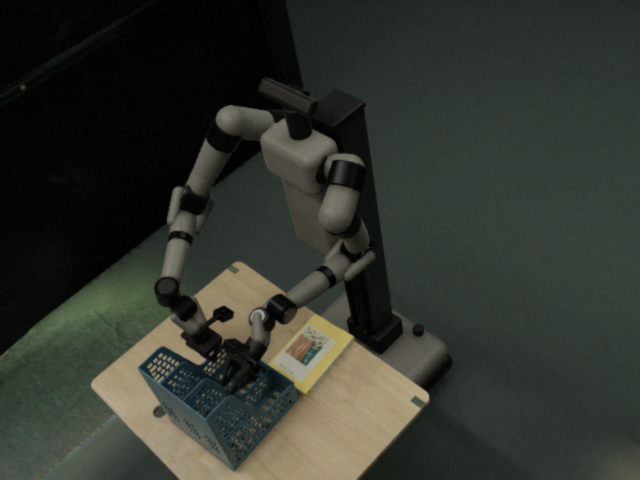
how much deeper in the frame is the spot at pixel <410, 330> than the spot at pixel <170, 299>
[1] 0.16 meters [2] 0.46 meters [3] 0.27 meters [4] 0.76 meters
[4]
how much deeper in the frame is the spot at pixel <16, 172> than the spot at pixel <186, 339>
[1] 0.86 meters [2] 0.44 meters [3] 0.23 meters
[1]
Estimate depth: the spot at pixel <195, 70>.
[1] 2.25 meters [2] 3.23 meters
[2]
